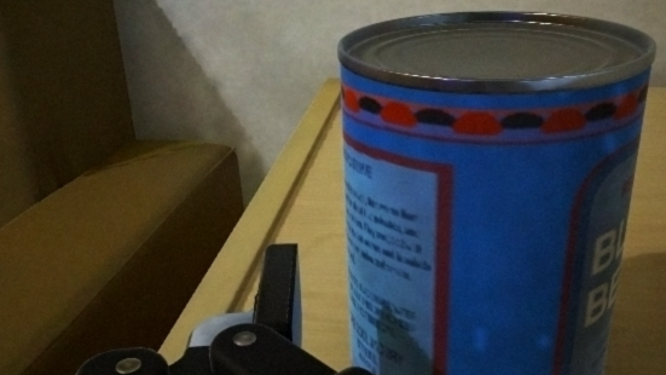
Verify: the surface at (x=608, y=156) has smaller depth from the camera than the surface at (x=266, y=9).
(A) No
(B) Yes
B
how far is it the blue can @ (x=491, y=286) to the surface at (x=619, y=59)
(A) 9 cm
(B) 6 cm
B
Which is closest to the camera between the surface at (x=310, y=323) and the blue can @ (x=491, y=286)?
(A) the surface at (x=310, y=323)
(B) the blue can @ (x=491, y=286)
B
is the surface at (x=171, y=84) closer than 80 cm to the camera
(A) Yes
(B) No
A
